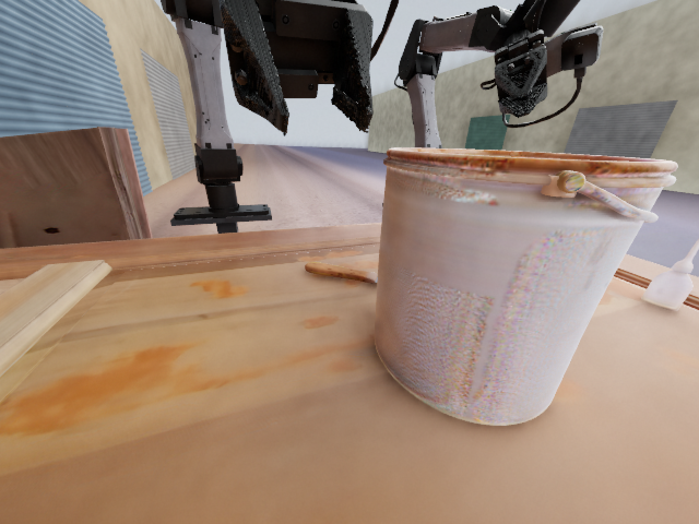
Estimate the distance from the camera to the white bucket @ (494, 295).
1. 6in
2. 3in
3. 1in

1. 6in

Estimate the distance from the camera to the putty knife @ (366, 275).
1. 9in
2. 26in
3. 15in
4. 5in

3. 15in

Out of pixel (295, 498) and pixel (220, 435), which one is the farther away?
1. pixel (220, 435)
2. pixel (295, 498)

1. pixel (220, 435)

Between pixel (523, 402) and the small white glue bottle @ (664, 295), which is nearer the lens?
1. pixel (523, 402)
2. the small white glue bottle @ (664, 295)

1. pixel (523, 402)

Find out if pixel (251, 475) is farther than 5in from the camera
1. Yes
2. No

1. Yes

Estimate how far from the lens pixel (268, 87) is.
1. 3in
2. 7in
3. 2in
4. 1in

2. 7in

